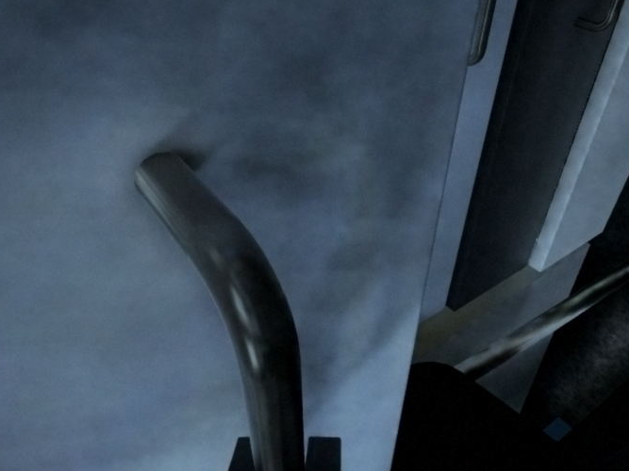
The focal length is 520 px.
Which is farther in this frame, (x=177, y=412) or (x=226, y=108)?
(x=177, y=412)

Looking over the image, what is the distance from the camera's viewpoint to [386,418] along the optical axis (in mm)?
186

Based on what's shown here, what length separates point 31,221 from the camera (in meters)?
0.071

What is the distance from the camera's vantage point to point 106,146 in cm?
7.2

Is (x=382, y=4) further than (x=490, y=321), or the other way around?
(x=490, y=321)

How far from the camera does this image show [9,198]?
6.8 centimetres

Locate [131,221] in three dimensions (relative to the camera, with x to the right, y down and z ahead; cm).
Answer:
(-2.8, -0.2, 8.0)

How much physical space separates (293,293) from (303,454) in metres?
0.040

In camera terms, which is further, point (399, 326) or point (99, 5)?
point (399, 326)

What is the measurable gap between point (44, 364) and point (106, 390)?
1.5 centimetres

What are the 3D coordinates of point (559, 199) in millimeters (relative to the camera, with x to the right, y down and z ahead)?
(288, -43, 609)

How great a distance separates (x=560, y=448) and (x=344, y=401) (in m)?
0.390

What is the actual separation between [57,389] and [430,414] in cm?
42.7

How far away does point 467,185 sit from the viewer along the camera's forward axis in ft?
1.656

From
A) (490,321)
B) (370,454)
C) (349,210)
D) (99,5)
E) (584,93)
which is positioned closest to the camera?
(99,5)

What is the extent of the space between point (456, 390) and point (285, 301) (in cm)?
47.2

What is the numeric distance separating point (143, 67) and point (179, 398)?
0.071m

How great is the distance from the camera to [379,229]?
0.121m

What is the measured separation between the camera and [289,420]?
0.070 meters

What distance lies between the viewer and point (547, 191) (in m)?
0.596

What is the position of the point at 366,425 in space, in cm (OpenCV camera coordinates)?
(1.8, 6.5, 17.9)

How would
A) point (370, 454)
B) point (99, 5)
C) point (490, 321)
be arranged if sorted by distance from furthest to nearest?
point (490, 321), point (370, 454), point (99, 5)

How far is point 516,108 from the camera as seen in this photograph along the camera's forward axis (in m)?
0.462
